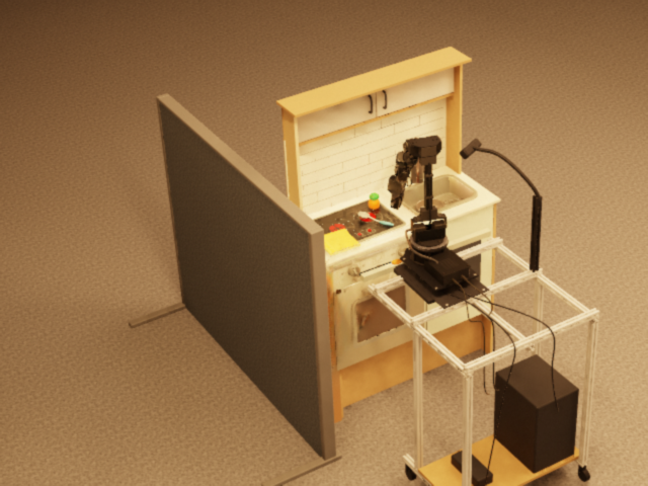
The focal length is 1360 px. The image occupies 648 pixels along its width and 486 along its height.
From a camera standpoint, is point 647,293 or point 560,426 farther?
point 647,293

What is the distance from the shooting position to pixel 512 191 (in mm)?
5632

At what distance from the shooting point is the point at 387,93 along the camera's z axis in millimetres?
4235

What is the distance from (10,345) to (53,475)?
740 millimetres

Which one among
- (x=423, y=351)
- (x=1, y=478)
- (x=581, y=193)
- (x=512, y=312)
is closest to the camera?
(x=1, y=478)

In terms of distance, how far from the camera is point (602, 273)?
5.112 meters

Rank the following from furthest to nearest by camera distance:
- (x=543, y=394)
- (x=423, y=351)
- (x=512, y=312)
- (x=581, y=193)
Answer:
(x=581, y=193), (x=512, y=312), (x=423, y=351), (x=543, y=394)

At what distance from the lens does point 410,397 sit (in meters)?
4.566

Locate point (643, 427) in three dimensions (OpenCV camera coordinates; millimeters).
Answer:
(1031, 597, 4386)

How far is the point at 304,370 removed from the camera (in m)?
4.209

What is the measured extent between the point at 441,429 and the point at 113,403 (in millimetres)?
1115

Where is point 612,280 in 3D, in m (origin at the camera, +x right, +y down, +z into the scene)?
(1.075, 0.142, 5.071)

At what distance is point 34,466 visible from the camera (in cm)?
436.7

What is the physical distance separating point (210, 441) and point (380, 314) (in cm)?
69.7

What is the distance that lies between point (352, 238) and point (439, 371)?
28.60 inches

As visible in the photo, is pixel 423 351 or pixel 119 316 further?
pixel 119 316

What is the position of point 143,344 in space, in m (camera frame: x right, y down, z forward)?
(-0.649, 0.365, 4.878)

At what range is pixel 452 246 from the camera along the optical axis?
164.15 inches

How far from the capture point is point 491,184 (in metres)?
5.687

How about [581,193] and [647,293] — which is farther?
[581,193]

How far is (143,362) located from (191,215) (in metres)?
0.566

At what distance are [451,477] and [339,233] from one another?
0.820 metres

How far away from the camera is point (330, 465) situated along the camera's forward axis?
14.131 ft
